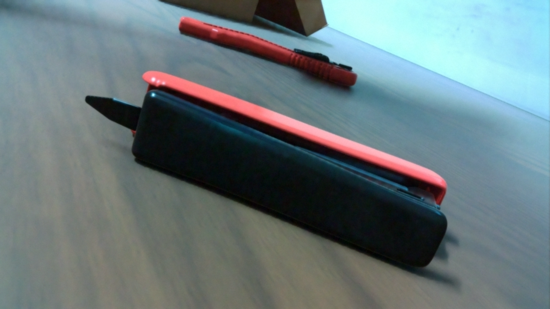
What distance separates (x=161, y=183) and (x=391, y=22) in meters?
0.91

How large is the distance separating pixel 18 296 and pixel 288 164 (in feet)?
0.24

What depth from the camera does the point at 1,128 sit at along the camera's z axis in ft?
0.46

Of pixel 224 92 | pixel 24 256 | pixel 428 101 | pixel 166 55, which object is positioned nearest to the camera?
pixel 24 256

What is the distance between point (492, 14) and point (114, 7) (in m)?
0.61

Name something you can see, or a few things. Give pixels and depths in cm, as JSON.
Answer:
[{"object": "stapler", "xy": [340, 204], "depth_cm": 13.6}, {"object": "red box cutter", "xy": [273, 50], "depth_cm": 40.3}]

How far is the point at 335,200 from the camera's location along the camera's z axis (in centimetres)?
13.6

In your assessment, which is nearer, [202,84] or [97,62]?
[97,62]

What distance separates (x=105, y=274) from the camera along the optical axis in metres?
0.10

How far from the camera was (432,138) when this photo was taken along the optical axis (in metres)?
0.32

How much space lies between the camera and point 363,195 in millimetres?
134

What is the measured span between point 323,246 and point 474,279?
47mm

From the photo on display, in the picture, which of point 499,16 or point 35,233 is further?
point 499,16

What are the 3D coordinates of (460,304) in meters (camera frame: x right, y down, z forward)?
(0.048, 0.038, 0.129)

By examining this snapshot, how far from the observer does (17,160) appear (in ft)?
0.41

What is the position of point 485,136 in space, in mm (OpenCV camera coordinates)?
(166, -14, 396)

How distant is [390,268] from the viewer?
0.443ft

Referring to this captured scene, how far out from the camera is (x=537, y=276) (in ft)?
0.53
